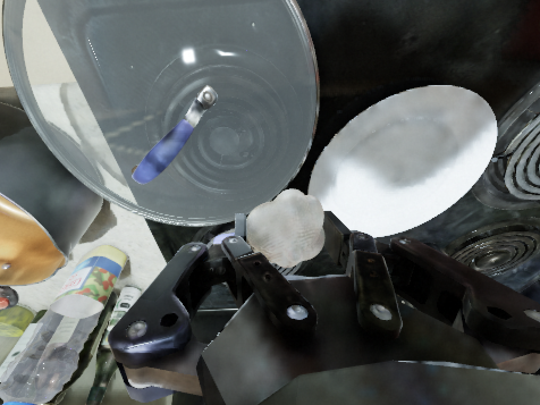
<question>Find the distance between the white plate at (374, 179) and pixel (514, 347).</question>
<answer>Close to 10.8 inches.</answer>
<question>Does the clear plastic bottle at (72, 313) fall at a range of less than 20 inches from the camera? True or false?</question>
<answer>True</answer>
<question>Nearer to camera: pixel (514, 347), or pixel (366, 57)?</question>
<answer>Going with pixel (514, 347).</answer>
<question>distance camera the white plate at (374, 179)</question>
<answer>It's about 13.2 inches away.</answer>
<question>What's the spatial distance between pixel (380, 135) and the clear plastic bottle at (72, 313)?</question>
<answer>I get 20.1 inches.</answer>
